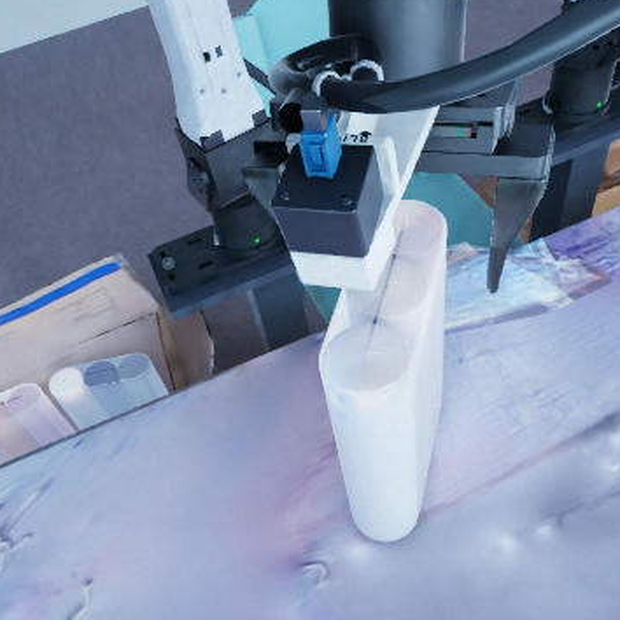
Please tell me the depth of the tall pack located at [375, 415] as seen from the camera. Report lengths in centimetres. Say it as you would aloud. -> thirty-three centimetres
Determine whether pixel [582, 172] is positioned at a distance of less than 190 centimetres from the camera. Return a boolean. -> true
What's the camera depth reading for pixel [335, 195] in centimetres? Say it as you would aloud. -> twenty-one centimetres
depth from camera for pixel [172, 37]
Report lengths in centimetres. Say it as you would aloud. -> forty-eight centimetres
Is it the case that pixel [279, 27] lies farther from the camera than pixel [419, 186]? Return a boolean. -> false
